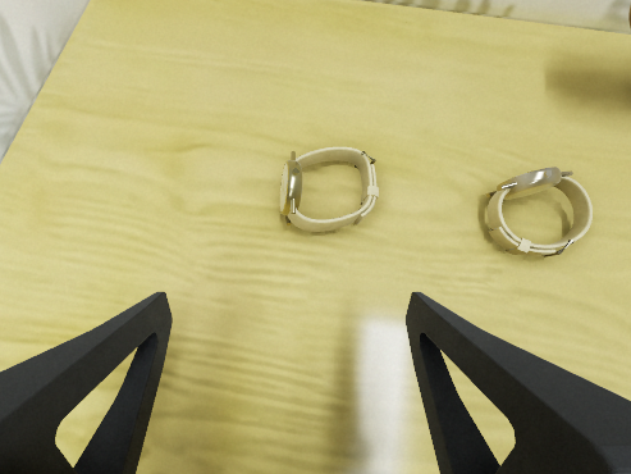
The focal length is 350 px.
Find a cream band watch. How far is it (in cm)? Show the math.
Pixel: (296, 182)
Endpoints: (280, 189), (378, 189)
Apparent size = 378 - 280 = 98 px
True size ≈ 5.9 cm
Depth = focal length × true size / apparent size = 350 × 5.9 / 98 = 21.1 cm
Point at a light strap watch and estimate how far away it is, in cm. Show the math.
Pixel: (510, 188)
Endpoints: (531, 171), (548, 255)
Apparent size = √((548 - 531)² + (255 - 171)²) = 86 px
True size ≈ 4.8 cm
Depth = focal length × true size / apparent size = 350 × 4.8 / 86 = 19.5 cm
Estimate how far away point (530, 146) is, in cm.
23.6
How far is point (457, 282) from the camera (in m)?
0.205
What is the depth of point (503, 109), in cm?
24.6
